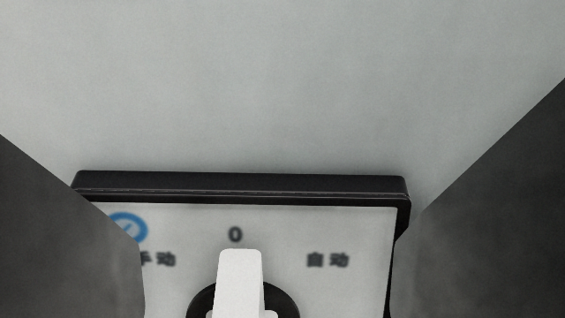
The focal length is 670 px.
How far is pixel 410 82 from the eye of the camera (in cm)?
9.4

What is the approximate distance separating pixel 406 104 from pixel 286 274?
3.2 cm

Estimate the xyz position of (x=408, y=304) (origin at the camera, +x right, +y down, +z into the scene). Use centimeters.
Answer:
(1.6, 1.8, 8.3)

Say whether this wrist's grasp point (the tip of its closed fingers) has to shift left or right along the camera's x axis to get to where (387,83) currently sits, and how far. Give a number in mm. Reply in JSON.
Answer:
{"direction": "right", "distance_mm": 17}

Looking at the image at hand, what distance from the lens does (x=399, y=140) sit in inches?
3.88

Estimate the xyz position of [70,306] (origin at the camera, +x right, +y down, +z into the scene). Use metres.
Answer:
(-0.021, 0.014, 0.065)

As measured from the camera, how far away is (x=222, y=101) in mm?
95

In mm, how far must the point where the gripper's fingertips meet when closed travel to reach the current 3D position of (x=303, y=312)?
17

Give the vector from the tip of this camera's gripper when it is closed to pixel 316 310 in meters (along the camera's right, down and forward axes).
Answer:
(0.008, 0.008, 0.013)

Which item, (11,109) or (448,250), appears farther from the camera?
(11,109)

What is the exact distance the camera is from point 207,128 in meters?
0.098

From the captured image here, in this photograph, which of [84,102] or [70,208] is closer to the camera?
[70,208]

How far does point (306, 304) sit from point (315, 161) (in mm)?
24

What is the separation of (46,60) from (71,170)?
0.70 inches

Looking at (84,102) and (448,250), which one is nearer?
(448,250)

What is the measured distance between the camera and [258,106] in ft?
0.314

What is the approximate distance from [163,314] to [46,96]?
39 mm

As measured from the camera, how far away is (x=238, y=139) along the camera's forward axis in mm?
99

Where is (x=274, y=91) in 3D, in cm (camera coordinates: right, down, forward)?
(-0.1, -0.9, 9.4)

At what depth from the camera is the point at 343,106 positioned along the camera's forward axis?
96 millimetres

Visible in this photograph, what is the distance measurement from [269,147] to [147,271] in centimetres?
2.8

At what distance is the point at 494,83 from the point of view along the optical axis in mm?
94

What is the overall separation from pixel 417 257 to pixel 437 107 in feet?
0.088

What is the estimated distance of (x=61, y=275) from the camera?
6.3cm
